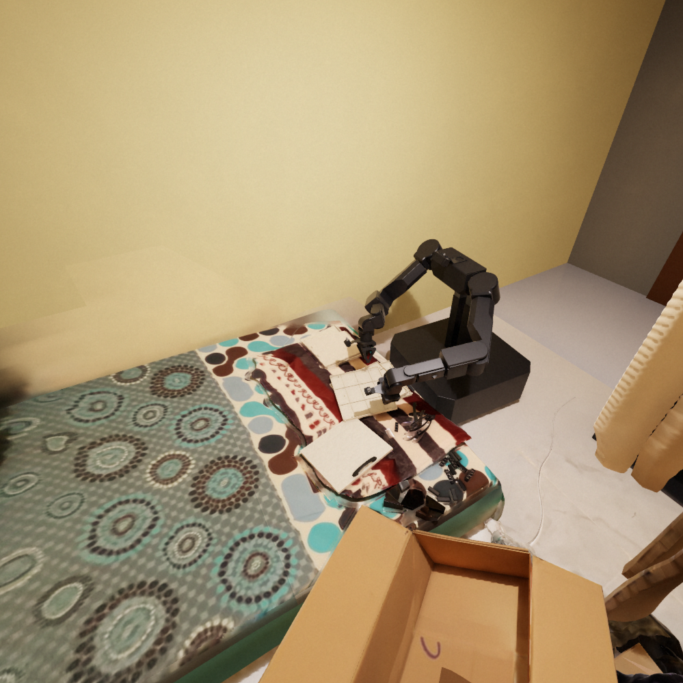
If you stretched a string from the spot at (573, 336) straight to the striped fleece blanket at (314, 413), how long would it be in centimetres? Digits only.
203
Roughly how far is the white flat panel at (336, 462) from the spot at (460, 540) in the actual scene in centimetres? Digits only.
50
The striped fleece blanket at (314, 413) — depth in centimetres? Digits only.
162
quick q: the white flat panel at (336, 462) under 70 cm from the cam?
Nope
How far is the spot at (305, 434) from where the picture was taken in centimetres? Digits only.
154
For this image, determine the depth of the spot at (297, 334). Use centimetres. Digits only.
210
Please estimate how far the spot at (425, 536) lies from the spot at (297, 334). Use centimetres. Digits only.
124
